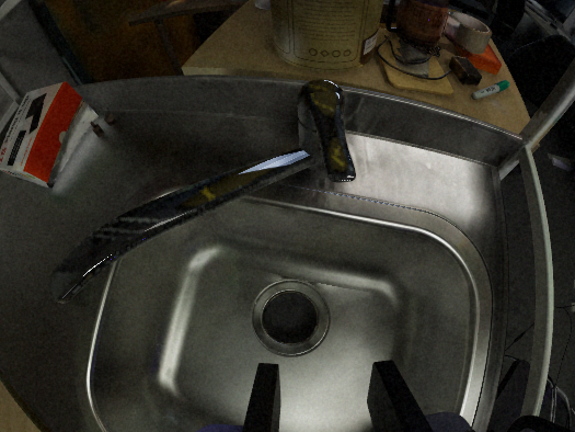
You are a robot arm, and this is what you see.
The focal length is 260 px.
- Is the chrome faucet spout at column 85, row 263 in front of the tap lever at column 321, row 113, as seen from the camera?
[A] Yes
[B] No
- [A] Yes
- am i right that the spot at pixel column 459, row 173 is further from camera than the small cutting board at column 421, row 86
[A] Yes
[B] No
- [B] No
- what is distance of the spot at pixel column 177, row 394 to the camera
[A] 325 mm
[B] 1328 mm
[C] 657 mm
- [A] 325 mm
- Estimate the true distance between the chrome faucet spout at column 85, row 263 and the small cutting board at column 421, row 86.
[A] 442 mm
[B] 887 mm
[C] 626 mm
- [A] 442 mm
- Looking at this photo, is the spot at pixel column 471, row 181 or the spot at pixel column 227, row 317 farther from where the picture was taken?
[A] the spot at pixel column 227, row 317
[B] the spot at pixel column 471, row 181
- [A] the spot at pixel column 227, row 317
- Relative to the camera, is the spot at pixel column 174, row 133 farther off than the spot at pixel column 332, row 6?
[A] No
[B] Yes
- [B] Yes
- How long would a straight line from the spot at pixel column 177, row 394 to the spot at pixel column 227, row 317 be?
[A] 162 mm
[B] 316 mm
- [A] 162 mm
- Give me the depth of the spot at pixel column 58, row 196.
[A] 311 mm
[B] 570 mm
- [A] 311 mm
